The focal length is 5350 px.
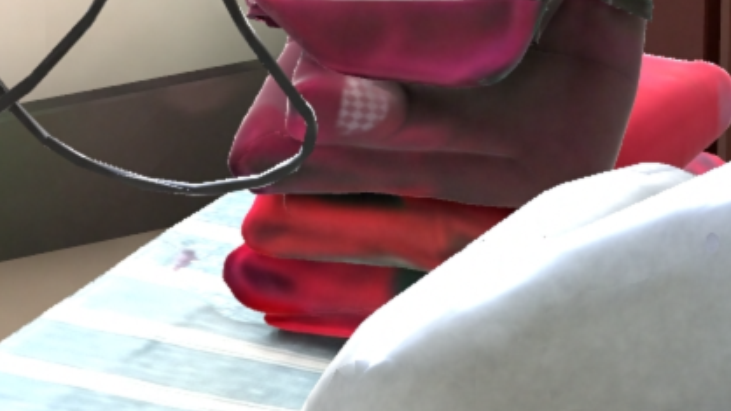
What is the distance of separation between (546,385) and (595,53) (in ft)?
3.407

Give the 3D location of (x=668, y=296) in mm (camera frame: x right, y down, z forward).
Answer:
(106, 32, 1866)

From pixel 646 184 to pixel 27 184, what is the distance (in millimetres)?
2285

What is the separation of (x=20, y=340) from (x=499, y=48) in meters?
0.329

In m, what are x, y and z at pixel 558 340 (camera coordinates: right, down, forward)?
(0.068, 0.047, 1.869)

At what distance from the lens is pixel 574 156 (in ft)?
9.387

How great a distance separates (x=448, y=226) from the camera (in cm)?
291.8

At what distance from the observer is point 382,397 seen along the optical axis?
1864 millimetres

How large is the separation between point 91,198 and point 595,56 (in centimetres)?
144.7

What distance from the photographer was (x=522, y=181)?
287.9 centimetres

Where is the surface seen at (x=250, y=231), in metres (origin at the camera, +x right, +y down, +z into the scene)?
(-0.063, 0.015, 2.960)

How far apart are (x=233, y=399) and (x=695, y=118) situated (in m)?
0.334

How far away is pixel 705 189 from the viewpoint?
188.5 centimetres

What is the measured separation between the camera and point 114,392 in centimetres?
290.1

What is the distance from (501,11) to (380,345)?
39.43 inches

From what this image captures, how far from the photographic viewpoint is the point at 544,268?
74.34 inches

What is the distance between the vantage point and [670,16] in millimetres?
3959

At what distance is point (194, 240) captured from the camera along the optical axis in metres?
3.112
